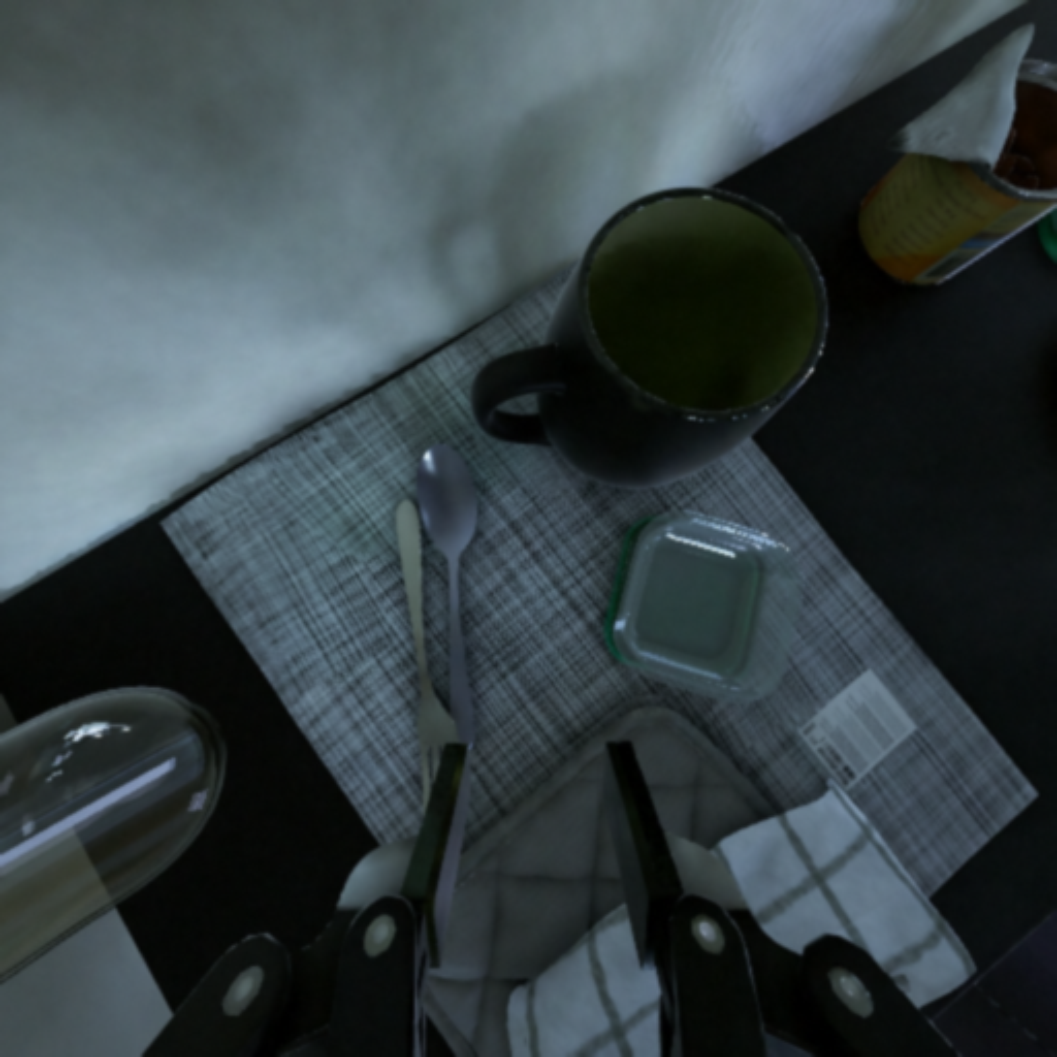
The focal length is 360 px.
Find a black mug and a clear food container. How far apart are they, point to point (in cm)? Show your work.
Black mug: at (634, 351), depth ≈ 21.7 cm
Clear food container: at (707, 605), depth ≈ 21.6 cm
Difference across the image ≈ 16.1 cm
Depth difference = 21.7 − 21.6 = 0.1 cm
Total distance = √(difference across the image² + depth difference²) = √(16.1² + 0.1²) = 16.1 cm
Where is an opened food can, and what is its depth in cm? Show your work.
Location: (936, 230)
Edges: (925, 113), (1026, 226)
Size in pixels = √((1026 − 925)² + (226 − 113)²) = 152 px
Physical size ≈ 8.7 cm
Depth = focal length × physical size / size in pixels = 360 × 8.7 / 152 = 20.6 cm
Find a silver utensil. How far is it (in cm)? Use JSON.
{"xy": [442, 519], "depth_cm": 21.9}
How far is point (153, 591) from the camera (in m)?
0.214
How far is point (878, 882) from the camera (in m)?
0.173
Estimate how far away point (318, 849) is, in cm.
20.3
